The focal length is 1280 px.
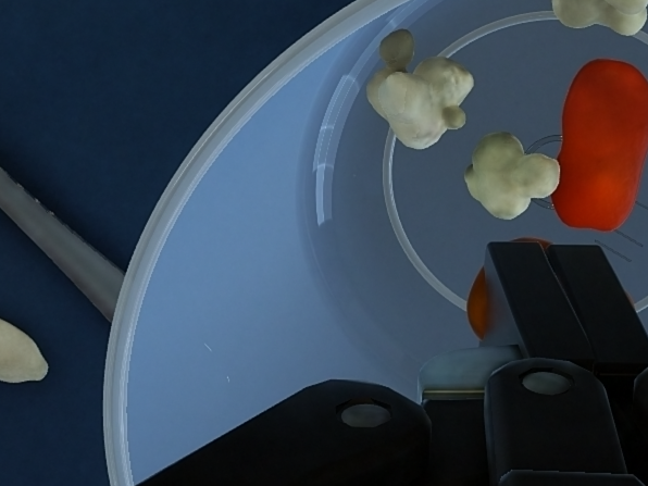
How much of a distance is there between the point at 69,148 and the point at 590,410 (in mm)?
174

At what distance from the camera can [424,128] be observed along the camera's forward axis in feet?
0.819

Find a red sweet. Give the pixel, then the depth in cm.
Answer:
[597, 160], 25.5 cm

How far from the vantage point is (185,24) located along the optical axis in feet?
0.854

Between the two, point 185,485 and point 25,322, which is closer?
point 185,485

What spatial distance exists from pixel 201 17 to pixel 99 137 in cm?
3.4

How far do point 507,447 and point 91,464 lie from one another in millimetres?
197

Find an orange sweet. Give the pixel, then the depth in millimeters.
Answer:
[475,294], 167 millimeters

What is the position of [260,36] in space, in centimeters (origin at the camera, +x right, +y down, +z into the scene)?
(-1.3, -4.2, 26.0)

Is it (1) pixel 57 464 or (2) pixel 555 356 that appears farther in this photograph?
(1) pixel 57 464

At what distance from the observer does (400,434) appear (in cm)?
11.4

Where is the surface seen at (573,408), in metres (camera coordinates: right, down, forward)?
(0.023, 0.015, 0.119)

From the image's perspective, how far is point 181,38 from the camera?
0.261m

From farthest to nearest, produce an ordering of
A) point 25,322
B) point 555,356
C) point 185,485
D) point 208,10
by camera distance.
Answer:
point 25,322, point 208,10, point 555,356, point 185,485

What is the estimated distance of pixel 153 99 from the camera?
0.871ft

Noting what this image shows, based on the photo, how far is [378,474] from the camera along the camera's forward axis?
112mm

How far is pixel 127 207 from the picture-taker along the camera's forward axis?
0.273 metres

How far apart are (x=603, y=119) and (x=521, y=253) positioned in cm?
10.0

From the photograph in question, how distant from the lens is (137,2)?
0.259 meters
